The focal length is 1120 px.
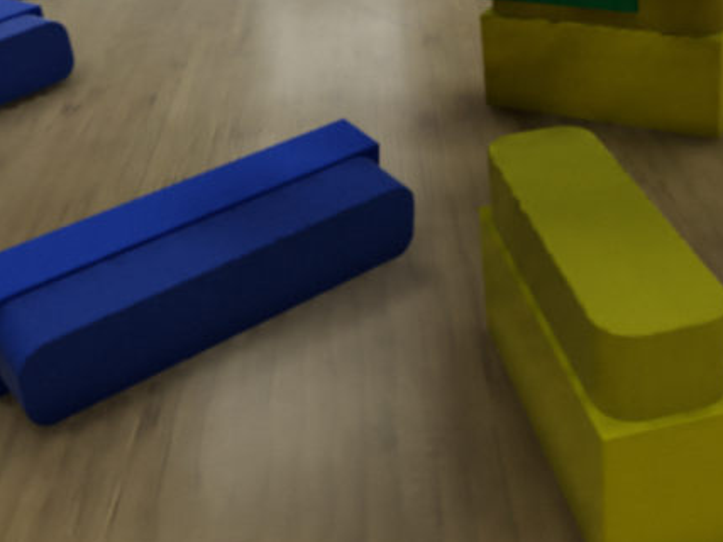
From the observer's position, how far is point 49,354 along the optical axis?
28.8 cm

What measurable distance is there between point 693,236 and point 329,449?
13.6cm

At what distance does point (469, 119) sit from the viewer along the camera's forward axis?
43.0 cm

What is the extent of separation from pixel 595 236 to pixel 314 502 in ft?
0.293

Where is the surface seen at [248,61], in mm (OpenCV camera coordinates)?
(-52, -96, 510)

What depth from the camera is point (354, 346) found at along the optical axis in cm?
31.3

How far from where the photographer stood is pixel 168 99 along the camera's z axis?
1.582ft

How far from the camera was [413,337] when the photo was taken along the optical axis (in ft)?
1.027

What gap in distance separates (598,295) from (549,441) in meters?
0.055

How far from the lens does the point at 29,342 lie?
0.287 m

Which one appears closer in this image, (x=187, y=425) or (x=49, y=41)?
(x=187, y=425)

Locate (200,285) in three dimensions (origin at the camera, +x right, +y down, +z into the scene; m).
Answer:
(-0.042, 0.003, 0.306)

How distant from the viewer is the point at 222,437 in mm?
288

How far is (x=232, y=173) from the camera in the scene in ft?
1.107

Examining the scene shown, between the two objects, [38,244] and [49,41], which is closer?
[38,244]

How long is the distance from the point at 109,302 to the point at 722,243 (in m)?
0.179

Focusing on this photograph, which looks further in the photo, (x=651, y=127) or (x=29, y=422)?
(x=651, y=127)
